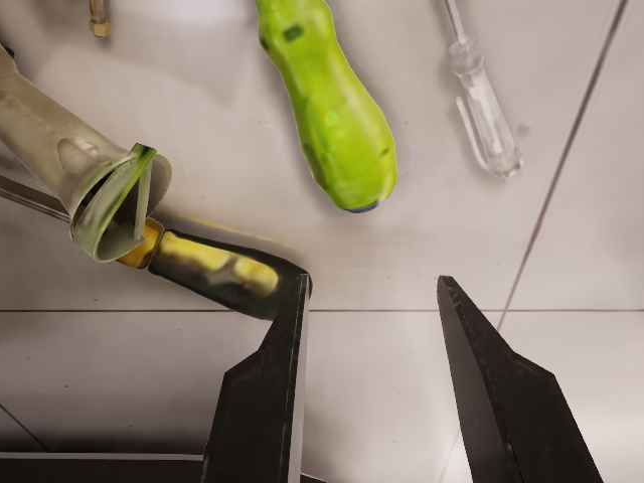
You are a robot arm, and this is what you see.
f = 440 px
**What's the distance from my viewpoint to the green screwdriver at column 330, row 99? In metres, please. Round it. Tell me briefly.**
About 0.17 m.

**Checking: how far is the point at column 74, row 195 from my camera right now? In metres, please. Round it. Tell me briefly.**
Depth: 0.13 m.

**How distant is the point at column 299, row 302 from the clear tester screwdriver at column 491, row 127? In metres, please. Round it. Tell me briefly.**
Roughly 0.14 m in a straight line.

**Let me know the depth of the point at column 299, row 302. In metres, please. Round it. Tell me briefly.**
Roughly 0.09 m from the viewpoint.

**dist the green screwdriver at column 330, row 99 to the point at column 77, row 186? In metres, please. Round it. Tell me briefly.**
Around 0.09 m, point to point.

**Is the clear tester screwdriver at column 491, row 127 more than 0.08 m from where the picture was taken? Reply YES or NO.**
YES

